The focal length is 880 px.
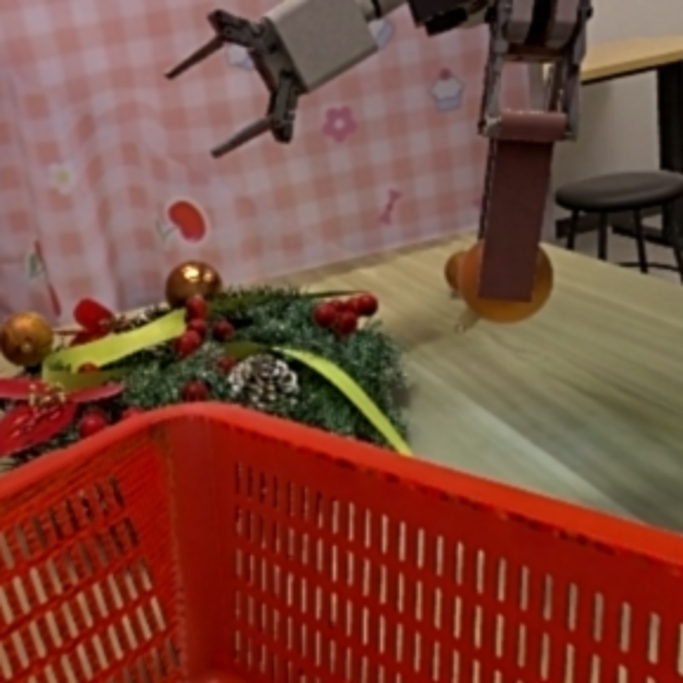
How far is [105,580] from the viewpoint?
0.35m

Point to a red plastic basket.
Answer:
[187,537]

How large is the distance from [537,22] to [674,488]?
258mm

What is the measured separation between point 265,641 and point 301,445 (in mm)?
86

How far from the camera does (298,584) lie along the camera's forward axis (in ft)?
1.11

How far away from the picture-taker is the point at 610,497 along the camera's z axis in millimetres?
481

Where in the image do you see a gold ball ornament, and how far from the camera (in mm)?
[22, 341], 570 mm

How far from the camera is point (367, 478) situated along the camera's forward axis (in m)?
0.31

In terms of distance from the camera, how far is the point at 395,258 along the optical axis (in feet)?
3.22

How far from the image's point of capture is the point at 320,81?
0.85 m

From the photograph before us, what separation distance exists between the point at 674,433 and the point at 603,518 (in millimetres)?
296

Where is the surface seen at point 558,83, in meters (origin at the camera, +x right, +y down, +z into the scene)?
(0.090, -0.109, 0.385)

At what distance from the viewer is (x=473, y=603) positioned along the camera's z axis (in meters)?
0.28

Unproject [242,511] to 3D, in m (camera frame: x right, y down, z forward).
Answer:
(-0.041, 0.069, 0.358)

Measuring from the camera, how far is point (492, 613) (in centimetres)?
28.1
